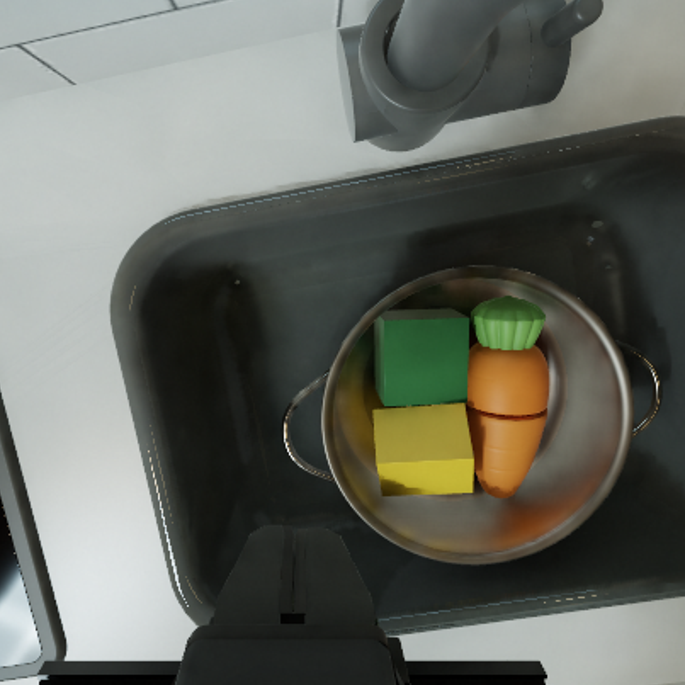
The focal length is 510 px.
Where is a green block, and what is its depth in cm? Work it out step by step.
Location: (441, 354)
Opposite edges: (420, 309), (424, 404)
Size in pixels = √((424 - 420)² + (404 - 309)²) = 95 px
Actual size ≈ 4.2 cm
Distance from the camera = focal length · actual size / size in pixels = 510 · 4.2 / 95 = 22.5 cm
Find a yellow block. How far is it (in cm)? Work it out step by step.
Location: (405, 444)
Opposite edges: (375, 453), (472, 447)
Size in pixels = √((472 - 375)² + (453 - 447)²) = 97 px
Actual size ≈ 4.0 cm
Distance from the camera = focal length · actual size / size in pixels = 510 · 4.0 / 97 = 21.0 cm
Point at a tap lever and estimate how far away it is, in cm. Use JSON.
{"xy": [556, 33], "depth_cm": 13.3}
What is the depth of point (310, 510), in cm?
26.5
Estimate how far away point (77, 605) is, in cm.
21.5
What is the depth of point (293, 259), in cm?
24.1
